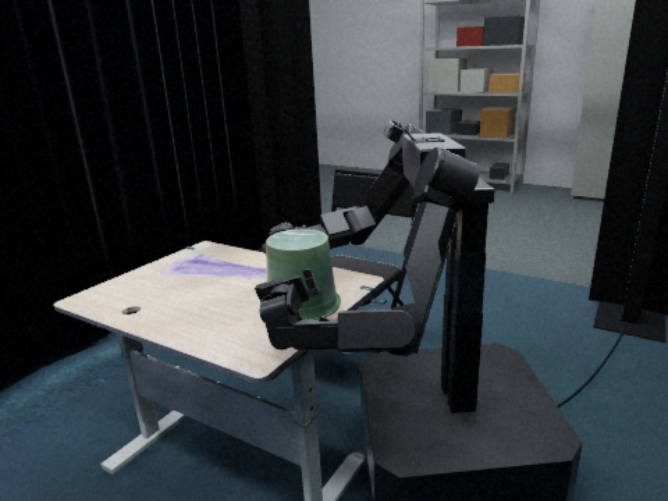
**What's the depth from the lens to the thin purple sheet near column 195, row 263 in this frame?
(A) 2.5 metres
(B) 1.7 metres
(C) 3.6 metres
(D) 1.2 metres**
B

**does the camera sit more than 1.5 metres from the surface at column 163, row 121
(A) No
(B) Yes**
B

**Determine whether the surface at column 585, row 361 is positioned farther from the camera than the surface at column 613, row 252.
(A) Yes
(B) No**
B

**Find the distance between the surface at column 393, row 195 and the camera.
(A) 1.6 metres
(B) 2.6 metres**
A

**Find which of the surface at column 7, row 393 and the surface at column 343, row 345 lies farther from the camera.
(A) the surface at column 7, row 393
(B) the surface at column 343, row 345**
A

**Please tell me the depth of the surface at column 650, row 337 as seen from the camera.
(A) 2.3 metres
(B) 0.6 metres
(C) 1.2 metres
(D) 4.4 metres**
A

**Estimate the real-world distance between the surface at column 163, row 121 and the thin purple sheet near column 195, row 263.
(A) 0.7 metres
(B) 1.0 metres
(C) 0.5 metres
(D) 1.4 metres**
D

